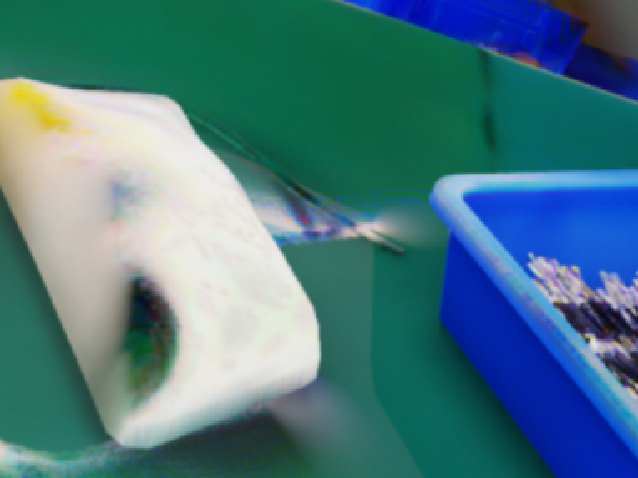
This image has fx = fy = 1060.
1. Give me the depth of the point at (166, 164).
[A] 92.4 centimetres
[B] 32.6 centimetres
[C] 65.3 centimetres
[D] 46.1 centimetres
[D] 46.1 centimetres
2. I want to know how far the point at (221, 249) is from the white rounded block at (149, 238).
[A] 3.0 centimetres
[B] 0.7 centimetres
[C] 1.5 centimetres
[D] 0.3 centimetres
[A] 3.0 centimetres
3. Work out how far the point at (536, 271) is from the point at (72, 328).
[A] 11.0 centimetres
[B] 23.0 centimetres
[B] 23.0 centimetres
